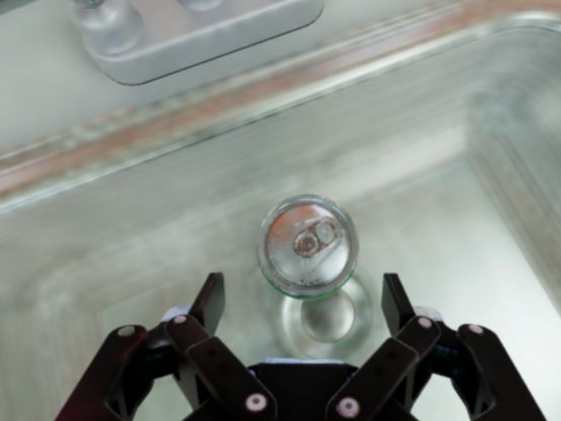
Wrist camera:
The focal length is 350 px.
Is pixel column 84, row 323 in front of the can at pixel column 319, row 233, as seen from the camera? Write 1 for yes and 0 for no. 0
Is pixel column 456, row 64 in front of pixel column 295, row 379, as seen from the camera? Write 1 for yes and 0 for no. 0
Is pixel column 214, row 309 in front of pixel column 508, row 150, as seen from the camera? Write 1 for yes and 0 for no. 1
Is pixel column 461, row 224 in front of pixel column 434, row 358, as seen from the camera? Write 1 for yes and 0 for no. 0
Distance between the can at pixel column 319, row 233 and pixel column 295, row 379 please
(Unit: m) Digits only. 0.080
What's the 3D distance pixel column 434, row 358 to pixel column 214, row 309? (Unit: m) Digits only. 0.100
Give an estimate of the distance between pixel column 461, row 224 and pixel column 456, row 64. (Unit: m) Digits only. 0.128
